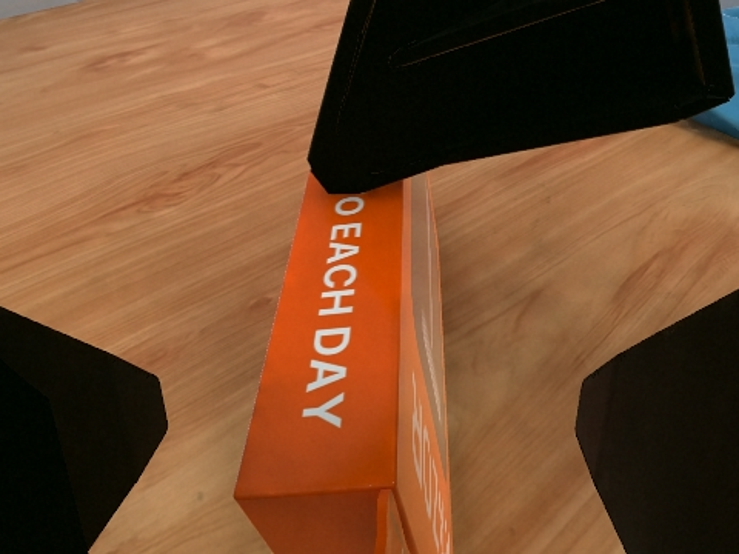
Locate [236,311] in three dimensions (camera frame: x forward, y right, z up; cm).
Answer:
(25.3, -5.5, -1.4)

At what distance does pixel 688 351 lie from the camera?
67mm

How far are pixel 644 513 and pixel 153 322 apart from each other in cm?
21.4

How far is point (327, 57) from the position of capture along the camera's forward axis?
0.443 m

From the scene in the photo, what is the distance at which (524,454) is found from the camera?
0.195 metres

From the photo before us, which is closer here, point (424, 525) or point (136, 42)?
point (424, 525)

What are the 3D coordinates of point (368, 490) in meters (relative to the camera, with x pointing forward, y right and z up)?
(0.083, 0.000, -0.029)

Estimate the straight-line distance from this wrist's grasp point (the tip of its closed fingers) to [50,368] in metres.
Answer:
0.048

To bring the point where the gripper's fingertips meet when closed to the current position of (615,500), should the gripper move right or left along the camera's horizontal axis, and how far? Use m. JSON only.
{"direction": "right", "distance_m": 0.037}

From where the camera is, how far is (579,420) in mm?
106

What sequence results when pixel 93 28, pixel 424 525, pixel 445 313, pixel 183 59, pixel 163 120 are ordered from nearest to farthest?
1. pixel 424 525
2. pixel 445 313
3. pixel 163 120
4. pixel 183 59
5. pixel 93 28

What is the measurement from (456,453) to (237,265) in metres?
0.134

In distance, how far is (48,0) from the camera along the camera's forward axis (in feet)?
1.770

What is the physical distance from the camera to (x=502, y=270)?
262mm

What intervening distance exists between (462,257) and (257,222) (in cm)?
10.3

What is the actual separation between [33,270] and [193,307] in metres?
0.082

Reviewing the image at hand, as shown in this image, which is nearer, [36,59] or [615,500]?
[615,500]

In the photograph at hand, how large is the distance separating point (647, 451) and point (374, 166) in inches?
3.09

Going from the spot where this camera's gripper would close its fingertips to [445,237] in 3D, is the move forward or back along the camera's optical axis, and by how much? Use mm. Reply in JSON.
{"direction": "forward", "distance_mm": 176}

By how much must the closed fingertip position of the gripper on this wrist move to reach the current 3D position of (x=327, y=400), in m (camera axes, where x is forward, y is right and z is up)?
(-0.010, -0.006, -0.004)

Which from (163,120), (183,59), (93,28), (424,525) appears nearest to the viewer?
(424,525)

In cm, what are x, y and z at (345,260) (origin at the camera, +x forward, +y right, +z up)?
(11.9, -0.5, 0.3)

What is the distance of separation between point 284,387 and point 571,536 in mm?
122

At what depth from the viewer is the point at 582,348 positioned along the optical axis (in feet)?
0.743

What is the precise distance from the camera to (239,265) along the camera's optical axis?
274 millimetres

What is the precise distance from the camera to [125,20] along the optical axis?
0.514 meters

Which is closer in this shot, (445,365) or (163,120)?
(445,365)
